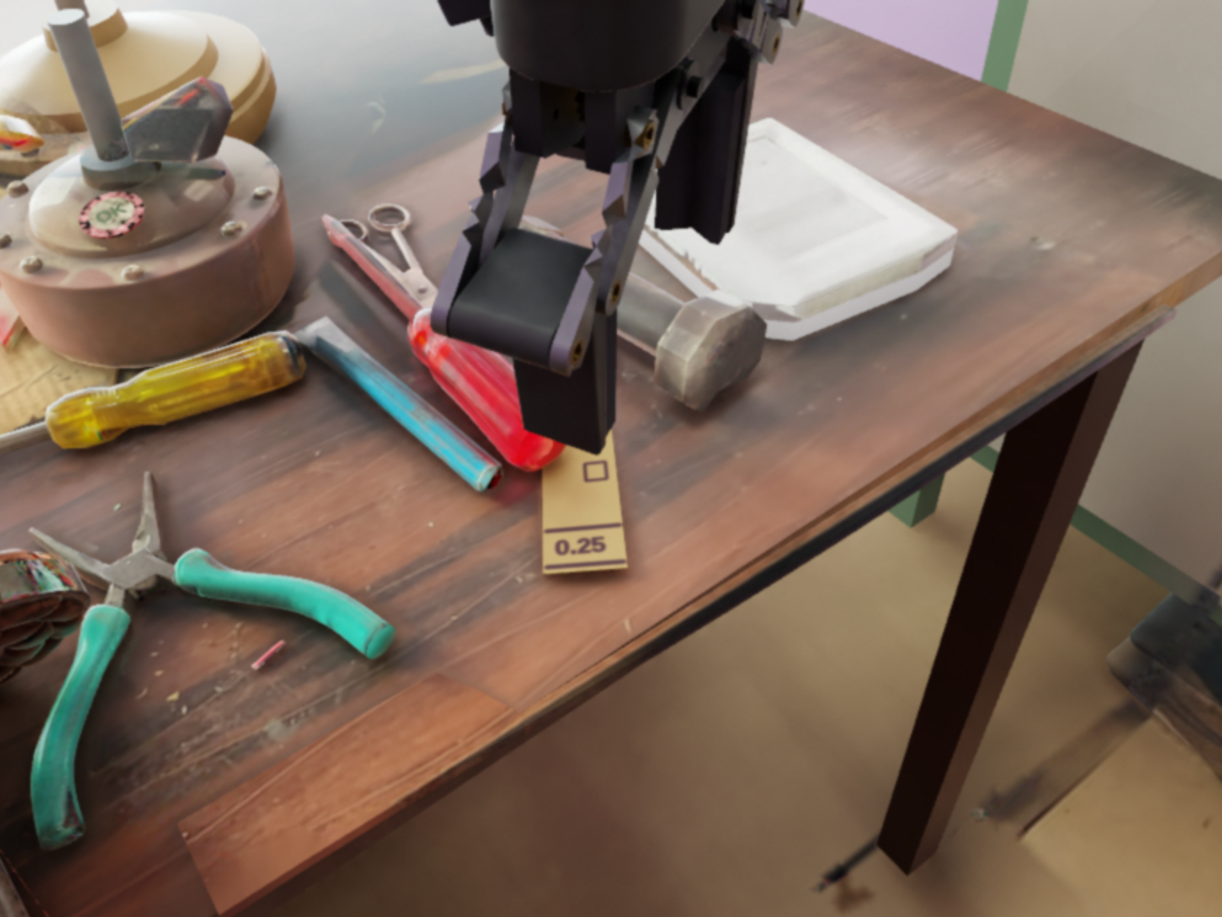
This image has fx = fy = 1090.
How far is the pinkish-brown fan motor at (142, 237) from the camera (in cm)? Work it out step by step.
Physical size ~ 13.7 cm
Endpoints: (104, 366), (188, 83)
Size in pixels = sqrt((188 - 104)**2 + (366 - 83)**2) = 295 px
Distance from the camera = focal length * physical size / size in pixels = 1090 * 13.7 / 295 = 50.6 cm
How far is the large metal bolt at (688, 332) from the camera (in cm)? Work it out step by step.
Physical size ~ 4.1 cm
Endpoints: (676, 397), (696, 298)
Size in pixels = sqrt((696 - 676)**2 + (397 - 298)**2) = 101 px
Distance from the camera = focal length * physical size / size in pixels = 1090 * 4.1 / 101 = 44.2 cm
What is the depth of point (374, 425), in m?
0.488
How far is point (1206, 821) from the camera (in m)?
1.080
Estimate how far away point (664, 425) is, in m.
0.469
